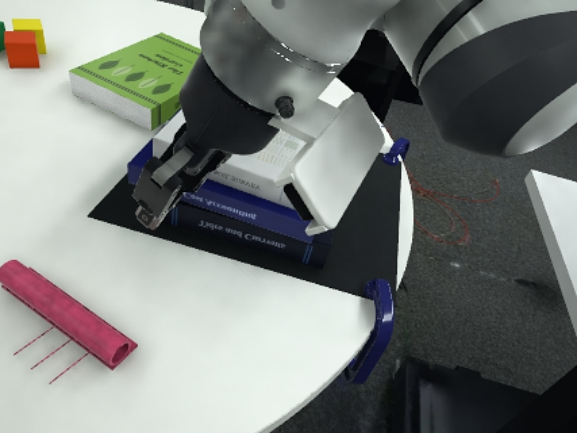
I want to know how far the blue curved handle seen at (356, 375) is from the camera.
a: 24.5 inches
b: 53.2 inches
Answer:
a
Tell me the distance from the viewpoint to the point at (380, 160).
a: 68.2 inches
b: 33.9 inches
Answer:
b
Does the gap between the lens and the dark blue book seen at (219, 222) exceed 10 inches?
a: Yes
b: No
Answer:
a
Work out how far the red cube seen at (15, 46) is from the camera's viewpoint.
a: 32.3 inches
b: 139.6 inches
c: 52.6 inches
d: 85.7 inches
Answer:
a
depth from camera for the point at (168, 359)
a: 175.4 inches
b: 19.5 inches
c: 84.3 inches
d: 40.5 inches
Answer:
b
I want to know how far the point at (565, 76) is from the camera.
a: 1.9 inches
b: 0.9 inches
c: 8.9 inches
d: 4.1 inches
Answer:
c
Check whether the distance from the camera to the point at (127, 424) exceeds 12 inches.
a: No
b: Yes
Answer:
b
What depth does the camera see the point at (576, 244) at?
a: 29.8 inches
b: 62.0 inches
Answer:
a
